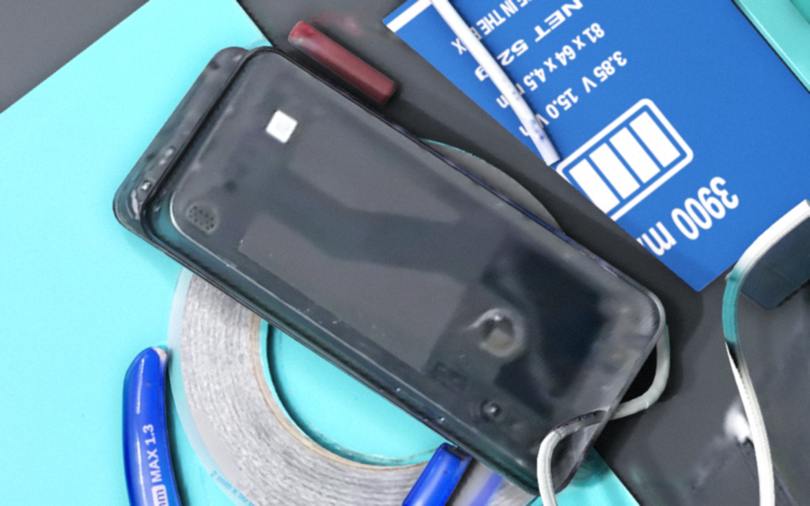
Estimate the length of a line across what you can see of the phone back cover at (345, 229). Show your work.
Actual span ≈ 15.8 cm
Endpoints: (193, 128), (615, 409)
Span in the image = √((615 − 193)² + (409 − 128)²) = 507 px
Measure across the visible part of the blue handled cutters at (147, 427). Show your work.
Actual span ≈ 1.4 cm
Endpoints: (121, 430), (166, 426)
Span in the image = √((166 − 121)² + (430 − 426)²) = 45 px
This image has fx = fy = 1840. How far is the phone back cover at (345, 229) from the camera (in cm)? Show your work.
Distance from the camera = focal length × actual span ÷ span in the image = 1840 × 15.8 ÷ 507 = 57.3 cm
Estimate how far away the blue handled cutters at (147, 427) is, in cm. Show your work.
Distance from the camera = focal length × actual span ÷ span in the image = 1840 × 1.4 ÷ 45 = 57.2 cm
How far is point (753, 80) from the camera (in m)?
0.606
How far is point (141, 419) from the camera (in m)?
0.583
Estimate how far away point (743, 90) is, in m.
0.605
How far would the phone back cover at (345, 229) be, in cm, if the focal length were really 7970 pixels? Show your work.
Distance from the camera = focal length × actual span ÷ span in the image = 7970 × 15.8 ÷ 507 = 248.4 cm
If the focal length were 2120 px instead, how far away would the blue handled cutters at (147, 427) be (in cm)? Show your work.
Distance from the camera = focal length × actual span ÷ span in the image = 2120 × 1.4 ÷ 45 = 66.0 cm
